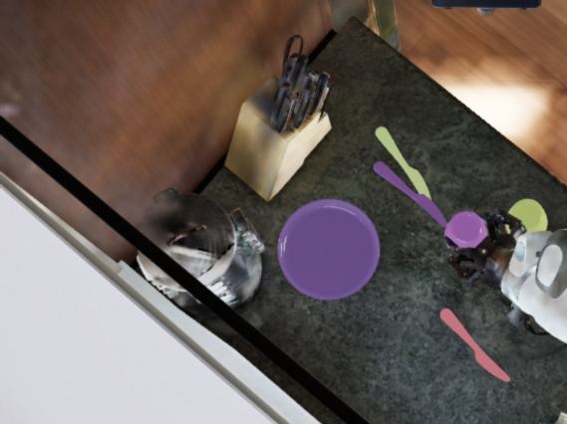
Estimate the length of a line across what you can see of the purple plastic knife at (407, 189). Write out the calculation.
Actual size ≈ 16.6 cm
Opposite edges: (374, 163), (445, 220)
Apparent size = √((445 - 374)² + (220 - 163)²) = 91 px
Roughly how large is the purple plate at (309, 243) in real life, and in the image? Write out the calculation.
Actual size ≈ 18.5 cm
Opposite edges: (278, 249), (379, 249)
Apparent size = 379 - 278 = 101 px
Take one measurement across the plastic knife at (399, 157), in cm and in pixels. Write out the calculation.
Actual size ≈ 16.4 cm
Opposite edges: (378, 128), (431, 199)
Apparent size = √((431 - 378)² + (199 - 128)²) = 89 px
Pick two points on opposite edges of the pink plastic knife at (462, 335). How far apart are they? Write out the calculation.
Actual size ≈ 16.9 cm
Opposite edges: (441, 310), (503, 381)
Apparent size = √((503 - 441)² + (381 - 310)²) = 94 px
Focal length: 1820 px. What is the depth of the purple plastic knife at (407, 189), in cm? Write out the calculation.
Distance = focal length × actual size / apparent size = 1820 × 16.6 / 91 = 332.0 cm
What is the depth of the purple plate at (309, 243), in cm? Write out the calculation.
Distance = focal length × actual size / apparent size = 1820 × 18.5 / 101 = 333.4 cm
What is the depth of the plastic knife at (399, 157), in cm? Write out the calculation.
Distance = focal length × actual size / apparent size = 1820 × 16.4 / 89 = 335.4 cm
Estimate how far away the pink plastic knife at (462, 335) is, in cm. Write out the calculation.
Distance = focal length × actual size / apparent size = 1820 × 16.9 / 94 = 327.2 cm
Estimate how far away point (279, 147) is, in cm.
317.7
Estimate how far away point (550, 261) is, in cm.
291.4
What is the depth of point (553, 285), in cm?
290.9
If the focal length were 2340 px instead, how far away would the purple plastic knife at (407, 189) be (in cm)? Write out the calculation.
Distance = focal length × actual size / apparent size = 2340 × 16.6 / 91 = 426.9 cm
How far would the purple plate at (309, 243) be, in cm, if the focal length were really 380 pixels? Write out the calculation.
Distance = focal length × actual size / apparent size = 380 × 18.5 / 101 = 69.6 cm
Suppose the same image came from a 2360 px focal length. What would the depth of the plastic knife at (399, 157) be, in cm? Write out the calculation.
Distance = focal length × actual size / apparent size = 2360 × 16.4 / 89 = 434.9 cm
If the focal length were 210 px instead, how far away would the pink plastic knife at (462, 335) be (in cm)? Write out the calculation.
Distance = focal length × actual size / apparent size = 210 × 16.9 / 94 = 37.8 cm
